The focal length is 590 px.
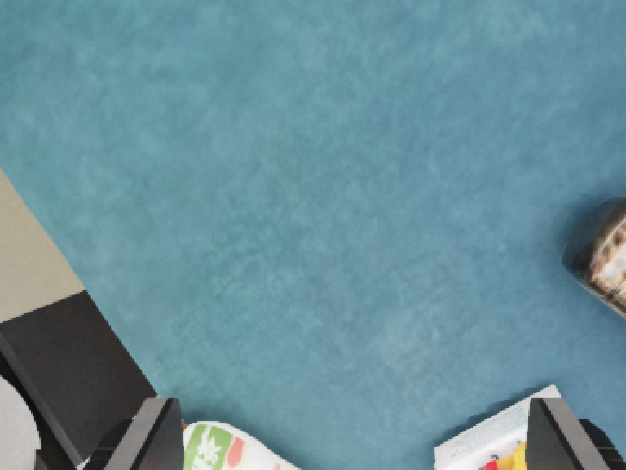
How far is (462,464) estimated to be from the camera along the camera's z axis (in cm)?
42.1

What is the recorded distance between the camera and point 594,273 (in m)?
0.366

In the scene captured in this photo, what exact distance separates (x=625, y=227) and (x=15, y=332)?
19.60 inches

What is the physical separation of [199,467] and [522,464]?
0.229 metres

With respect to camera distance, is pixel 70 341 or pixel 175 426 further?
pixel 70 341

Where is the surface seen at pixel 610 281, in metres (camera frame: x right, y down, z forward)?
(0.189, 0.029, 0.363)

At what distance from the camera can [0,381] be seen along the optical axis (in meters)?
0.497

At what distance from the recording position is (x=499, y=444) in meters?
0.414

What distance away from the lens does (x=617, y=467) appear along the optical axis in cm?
11.8

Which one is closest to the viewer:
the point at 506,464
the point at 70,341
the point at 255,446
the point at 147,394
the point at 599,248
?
the point at 599,248

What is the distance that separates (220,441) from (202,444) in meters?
0.013

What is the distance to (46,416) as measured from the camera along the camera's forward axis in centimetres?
52.2

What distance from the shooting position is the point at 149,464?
124mm

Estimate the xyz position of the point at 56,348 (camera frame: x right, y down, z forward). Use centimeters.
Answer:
(-24.0, 10.6, 56.7)

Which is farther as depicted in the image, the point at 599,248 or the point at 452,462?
the point at 452,462

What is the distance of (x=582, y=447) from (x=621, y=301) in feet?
0.935

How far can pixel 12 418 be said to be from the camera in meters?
0.485
